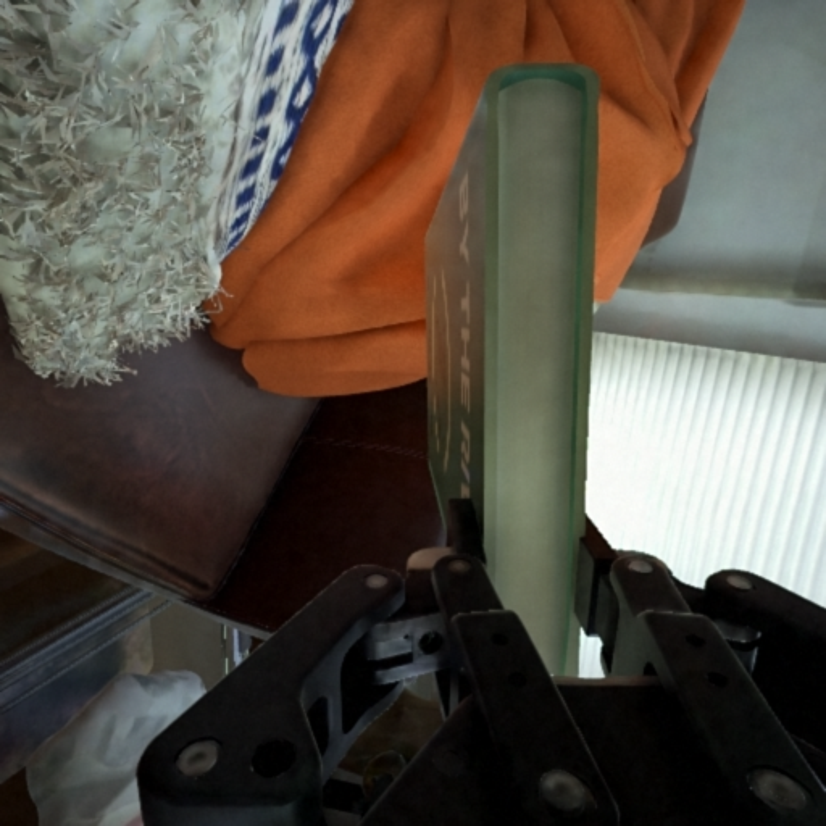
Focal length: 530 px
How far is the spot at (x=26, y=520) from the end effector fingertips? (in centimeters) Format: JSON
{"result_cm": 37.9}
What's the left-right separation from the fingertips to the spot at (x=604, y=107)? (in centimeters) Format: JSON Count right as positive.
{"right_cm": 10.5}
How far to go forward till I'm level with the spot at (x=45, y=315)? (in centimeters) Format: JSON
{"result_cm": 12.3}
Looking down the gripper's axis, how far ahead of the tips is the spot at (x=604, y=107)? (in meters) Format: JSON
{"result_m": 0.269}
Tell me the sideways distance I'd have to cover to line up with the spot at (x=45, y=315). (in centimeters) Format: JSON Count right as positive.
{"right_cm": -21.5}
